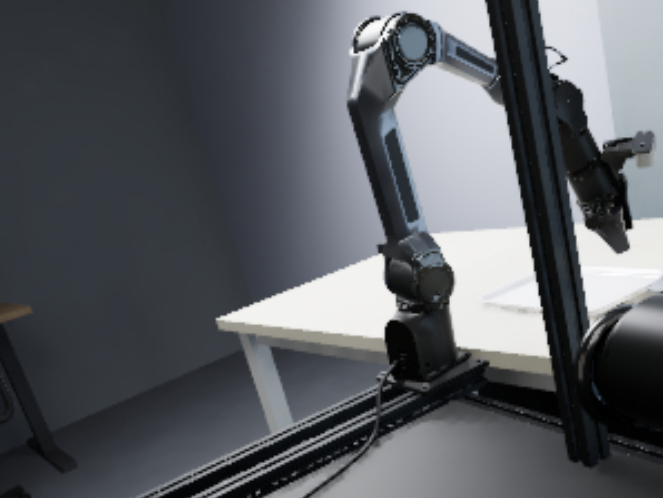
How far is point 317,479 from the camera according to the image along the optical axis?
78.0 centimetres

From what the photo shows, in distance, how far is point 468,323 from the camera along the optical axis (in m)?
1.067

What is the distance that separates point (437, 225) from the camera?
9.309 feet

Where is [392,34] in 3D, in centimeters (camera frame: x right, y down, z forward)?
(7.2, -23.6, 82.5)

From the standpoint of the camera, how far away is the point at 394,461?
0.770 m

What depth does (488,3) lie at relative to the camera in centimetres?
60.3

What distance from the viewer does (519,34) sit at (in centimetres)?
58.5

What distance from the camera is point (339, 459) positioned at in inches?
32.15

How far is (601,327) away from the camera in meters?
0.355

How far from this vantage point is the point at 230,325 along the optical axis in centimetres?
156.9

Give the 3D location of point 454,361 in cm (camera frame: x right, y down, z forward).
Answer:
(17.0, 15.4, 92.6)
